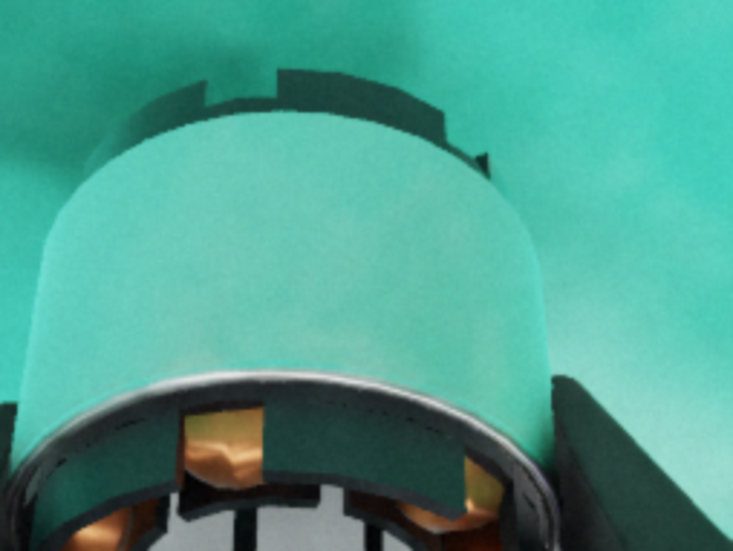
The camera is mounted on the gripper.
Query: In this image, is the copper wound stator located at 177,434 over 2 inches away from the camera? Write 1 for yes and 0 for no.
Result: 1
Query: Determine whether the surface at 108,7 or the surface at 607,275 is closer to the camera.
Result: The surface at 108,7
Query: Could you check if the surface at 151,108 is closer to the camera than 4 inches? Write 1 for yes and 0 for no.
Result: 0
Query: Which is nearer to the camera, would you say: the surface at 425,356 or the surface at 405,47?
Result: The surface at 425,356
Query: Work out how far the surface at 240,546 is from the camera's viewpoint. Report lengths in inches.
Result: 5.8 inches
